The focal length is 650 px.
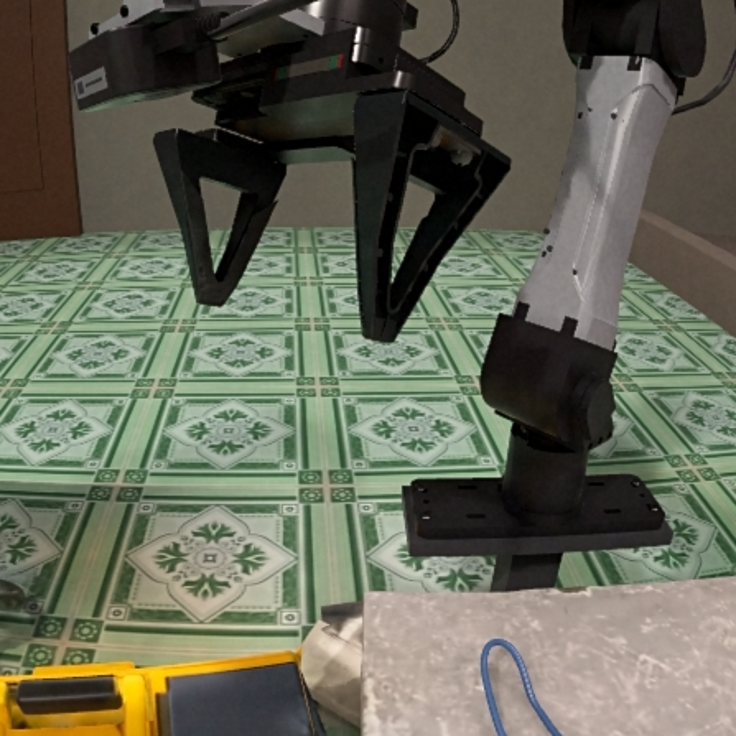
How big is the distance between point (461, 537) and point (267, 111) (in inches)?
13.15

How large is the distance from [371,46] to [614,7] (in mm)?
294

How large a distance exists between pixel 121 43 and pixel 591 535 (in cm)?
43.9

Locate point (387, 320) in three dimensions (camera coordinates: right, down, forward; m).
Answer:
(0.007, -0.016, 0.223)

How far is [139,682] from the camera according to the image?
0.389 meters

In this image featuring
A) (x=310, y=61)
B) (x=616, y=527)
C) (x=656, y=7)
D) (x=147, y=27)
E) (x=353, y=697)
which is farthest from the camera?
(x=353, y=697)

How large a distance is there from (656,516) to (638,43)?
34.1 cm

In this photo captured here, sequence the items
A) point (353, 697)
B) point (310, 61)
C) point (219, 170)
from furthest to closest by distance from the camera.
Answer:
point (353, 697), point (219, 170), point (310, 61)

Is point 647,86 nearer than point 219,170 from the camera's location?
No

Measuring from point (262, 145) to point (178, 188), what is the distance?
1.95 inches

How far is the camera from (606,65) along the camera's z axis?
39.3 cm

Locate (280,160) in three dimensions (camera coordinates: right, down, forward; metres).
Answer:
(-0.041, -0.101, 0.305)

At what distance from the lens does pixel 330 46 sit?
0.656 ft

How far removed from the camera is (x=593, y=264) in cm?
39.6

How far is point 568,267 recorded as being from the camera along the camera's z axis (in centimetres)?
40.5

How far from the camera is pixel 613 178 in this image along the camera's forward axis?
1.278 feet

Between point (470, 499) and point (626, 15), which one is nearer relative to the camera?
point (626, 15)

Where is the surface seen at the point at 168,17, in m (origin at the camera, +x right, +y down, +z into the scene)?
(-0.062, -0.116, 0.185)

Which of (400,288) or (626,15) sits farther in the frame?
(626,15)

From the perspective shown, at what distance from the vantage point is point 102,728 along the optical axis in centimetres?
35.5

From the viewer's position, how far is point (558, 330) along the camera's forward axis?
1.330ft

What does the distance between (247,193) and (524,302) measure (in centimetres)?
20.7

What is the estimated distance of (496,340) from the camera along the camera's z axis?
1.430ft
